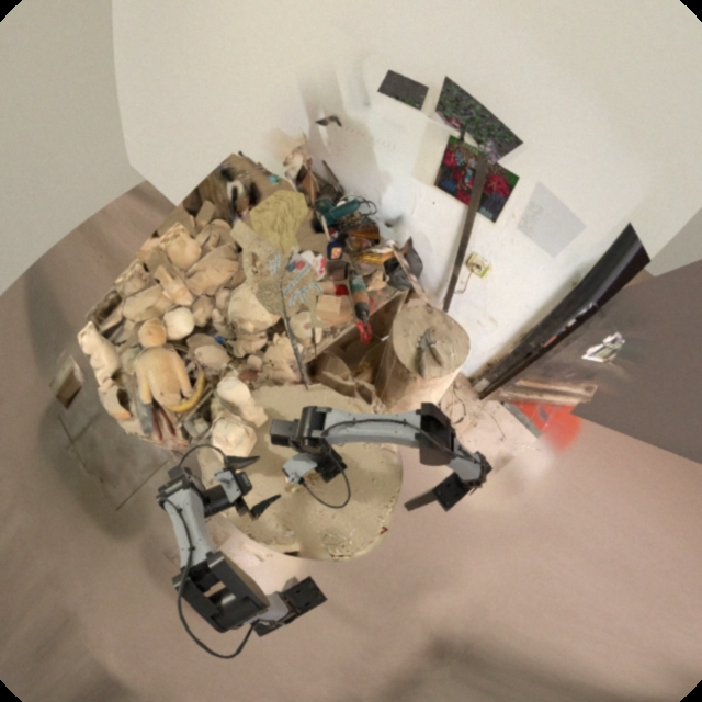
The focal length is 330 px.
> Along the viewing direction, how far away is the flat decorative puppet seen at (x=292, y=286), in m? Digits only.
0.765
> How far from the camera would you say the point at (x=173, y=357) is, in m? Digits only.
1.026
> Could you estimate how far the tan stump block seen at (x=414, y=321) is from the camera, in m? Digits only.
1.255
